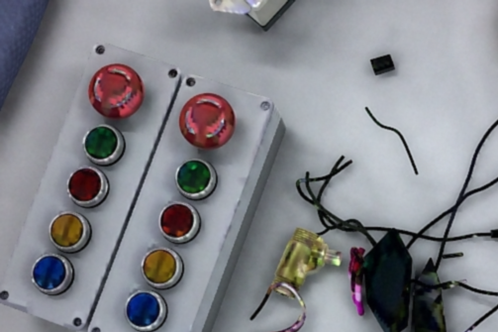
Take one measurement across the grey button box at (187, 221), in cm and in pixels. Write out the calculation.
Actual size: about 8.8 cm
Edge pixels: (136, 202), (244, 242)
Apparent size = sqrt((244 - 136)^2 + (242 - 202)^2) = 115 px
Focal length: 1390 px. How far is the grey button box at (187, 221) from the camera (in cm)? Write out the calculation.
Distance = focal length * actual size / apparent size = 1390 * 8.8 / 115 = 106.4 cm
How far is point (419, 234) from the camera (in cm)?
102.0
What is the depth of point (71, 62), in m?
1.085
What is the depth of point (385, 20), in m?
1.056
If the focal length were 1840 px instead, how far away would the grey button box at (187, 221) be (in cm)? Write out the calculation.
Distance = focal length * actual size / apparent size = 1840 * 8.8 / 115 = 140.8 cm
